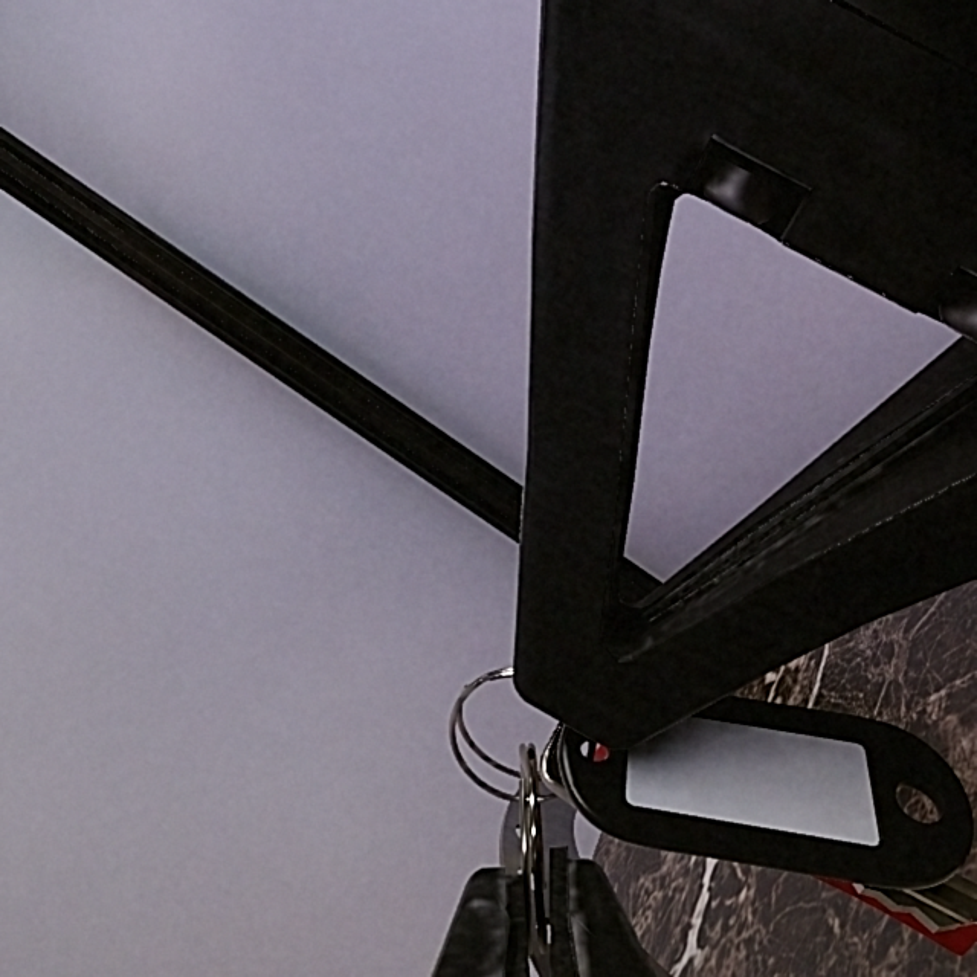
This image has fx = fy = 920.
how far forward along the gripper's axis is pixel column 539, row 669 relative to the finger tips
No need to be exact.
2 centimeters
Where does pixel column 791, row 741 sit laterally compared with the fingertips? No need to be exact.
right 3 centimeters
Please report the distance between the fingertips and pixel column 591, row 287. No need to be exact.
7 centimeters
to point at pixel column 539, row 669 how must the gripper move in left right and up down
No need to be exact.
right 0 centimeters and up 2 centimeters
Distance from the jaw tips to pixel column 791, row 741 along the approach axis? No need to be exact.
2 centimeters
